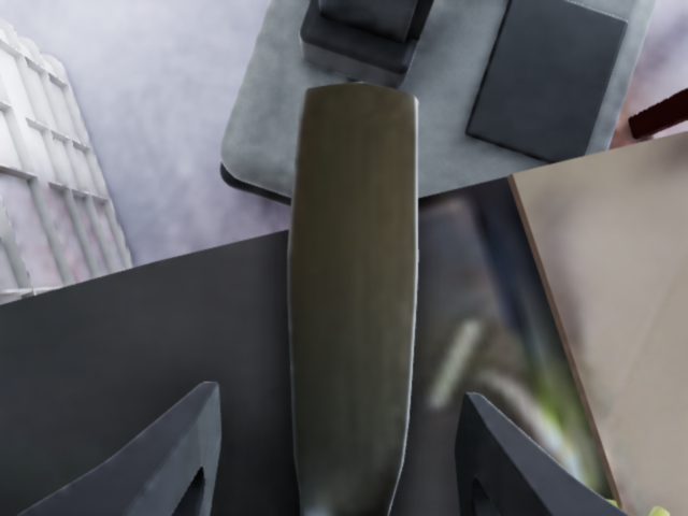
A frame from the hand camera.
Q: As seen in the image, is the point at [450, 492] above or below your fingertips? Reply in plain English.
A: The point at [450, 492] appears below the fingertips in the image.
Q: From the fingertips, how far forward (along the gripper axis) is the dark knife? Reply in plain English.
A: The dark knife: 0.6cm.
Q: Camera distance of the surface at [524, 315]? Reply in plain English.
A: Around 13.6cm.
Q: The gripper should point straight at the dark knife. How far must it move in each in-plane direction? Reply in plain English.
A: Move 0.2cm right and 0.7cm up.
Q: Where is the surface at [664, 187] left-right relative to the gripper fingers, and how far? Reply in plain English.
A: That's 6.6cm right.
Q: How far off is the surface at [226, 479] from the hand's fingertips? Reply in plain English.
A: Close to 3.5cm.
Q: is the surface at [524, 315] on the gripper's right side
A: yes
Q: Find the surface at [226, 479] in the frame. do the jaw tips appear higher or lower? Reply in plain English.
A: The jaw tips are higher in the frame.
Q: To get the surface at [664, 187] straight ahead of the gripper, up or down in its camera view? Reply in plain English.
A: The gripper should go up.
